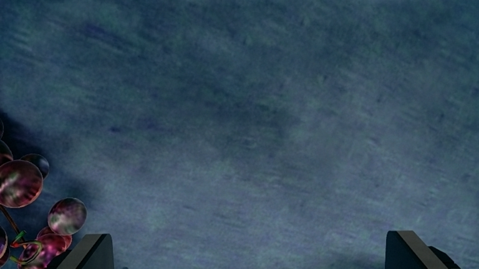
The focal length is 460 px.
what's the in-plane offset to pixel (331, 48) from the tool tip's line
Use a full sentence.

Getting the TCP in line with pixel (331, 48) takes 1.5 inches right and 2.6 inches up.

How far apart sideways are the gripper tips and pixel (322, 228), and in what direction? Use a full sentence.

Lining my fingers up with pixel (322, 228) takes a sideways move of 1.5 inches right.

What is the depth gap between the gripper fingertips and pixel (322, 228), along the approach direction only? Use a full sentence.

Along the tool axis, pixel (322, 228) sits beyond the tool tip by 3.0 inches.

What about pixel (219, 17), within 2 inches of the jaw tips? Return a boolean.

false

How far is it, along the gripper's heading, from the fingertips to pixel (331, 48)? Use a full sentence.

Projected onto the approach axis, the distance from the fingertips to pixel (331, 48) comes to 2.6 inches.

